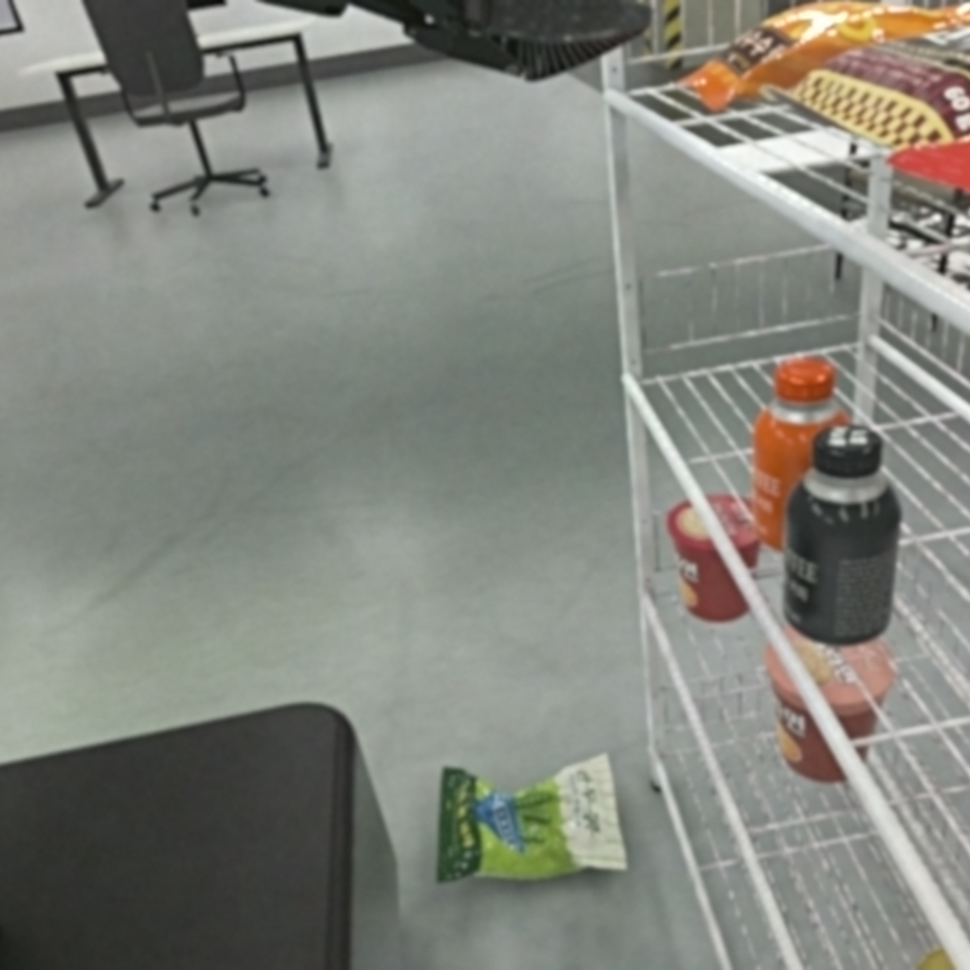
- the black capped bottle at <846, 460> real width: 6 centimeters
- the black capped bottle at <846, 460> measured length: 13 centimeters
